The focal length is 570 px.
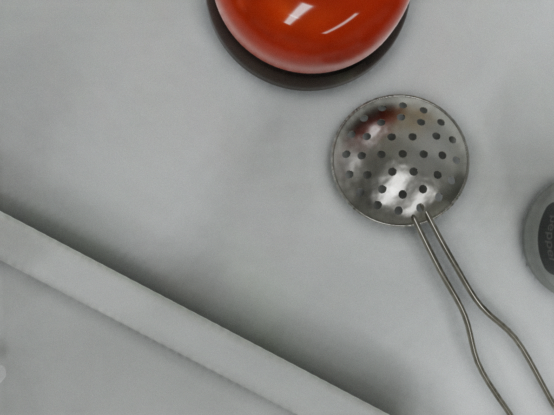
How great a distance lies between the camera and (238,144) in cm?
20.0

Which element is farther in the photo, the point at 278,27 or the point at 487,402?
the point at 487,402

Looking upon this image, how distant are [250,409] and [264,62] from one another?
4.62 inches

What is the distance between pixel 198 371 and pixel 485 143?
0.419 ft

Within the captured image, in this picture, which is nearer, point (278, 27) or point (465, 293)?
point (278, 27)

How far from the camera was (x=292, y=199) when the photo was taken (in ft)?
0.658

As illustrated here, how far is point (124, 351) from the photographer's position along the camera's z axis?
19.3cm

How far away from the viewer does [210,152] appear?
0.200 meters

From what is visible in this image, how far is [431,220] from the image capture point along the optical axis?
7.48 inches

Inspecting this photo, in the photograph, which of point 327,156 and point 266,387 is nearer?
point 266,387

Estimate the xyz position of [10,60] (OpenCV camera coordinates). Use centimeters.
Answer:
(-9.2, -5.1, 19.7)

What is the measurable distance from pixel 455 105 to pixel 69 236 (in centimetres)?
14.3

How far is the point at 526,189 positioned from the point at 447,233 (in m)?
0.032

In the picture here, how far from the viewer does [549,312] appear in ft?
0.668

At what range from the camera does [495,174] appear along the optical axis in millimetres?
203

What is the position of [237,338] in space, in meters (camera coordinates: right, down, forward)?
(-0.012, 0.039, 0.169)

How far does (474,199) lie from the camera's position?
0.203m

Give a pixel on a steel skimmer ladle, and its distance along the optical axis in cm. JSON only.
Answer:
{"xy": [452, 191], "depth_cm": 19.1}
